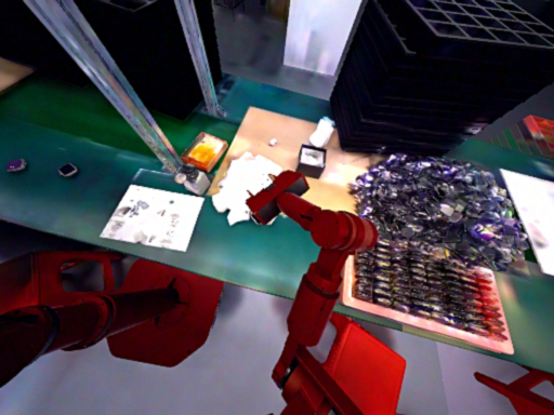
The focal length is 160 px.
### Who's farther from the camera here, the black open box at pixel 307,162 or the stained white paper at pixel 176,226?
the black open box

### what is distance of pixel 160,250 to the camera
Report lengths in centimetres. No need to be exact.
51 centimetres

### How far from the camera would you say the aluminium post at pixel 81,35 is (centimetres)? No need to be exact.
28 centimetres

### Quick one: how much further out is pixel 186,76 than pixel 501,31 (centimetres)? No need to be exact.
22 centimetres

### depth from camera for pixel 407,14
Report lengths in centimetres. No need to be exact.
45 centimetres

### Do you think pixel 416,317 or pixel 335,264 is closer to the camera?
pixel 335,264

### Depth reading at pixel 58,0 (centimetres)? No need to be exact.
24 centimetres

